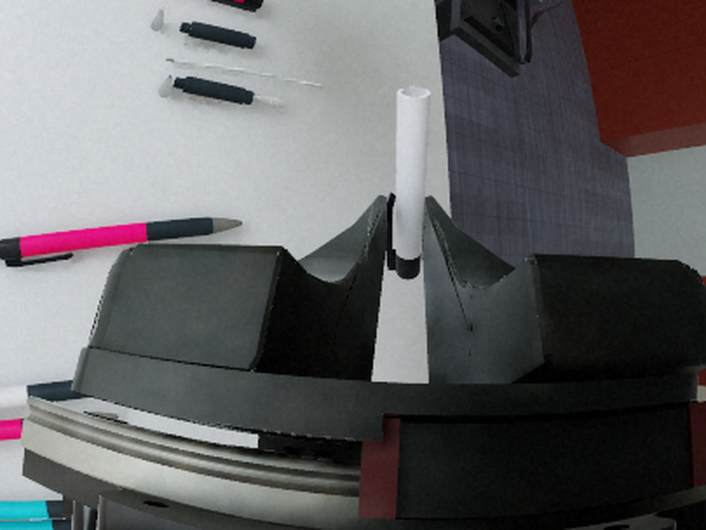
In this photo, does the white pen barrel at pixel [405, 260] lie less than 70 millimetres from the point the shot was taken from? (yes/no)

No.

Find the real distance, not the image one, between the surface at [344, 410] and the white pen barrel at pixel [405, 260]. Use millimetres.

133 millimetres.

For this image, is the camera closer to the surface at [344, 410] or not, when compared with the surface at [494, 262]? (yes/no)

Yes.

At what distance from the camera does the surface at [532, 518] appear? Use millimetres.

28 millimetres.

Quick one: depth of the surface at [39, 443]? Use millimetres.

35 millimetres.

What's the distance from my viewpoint to the surface at [183, 489]? Use millimetres.

32 millimetres.

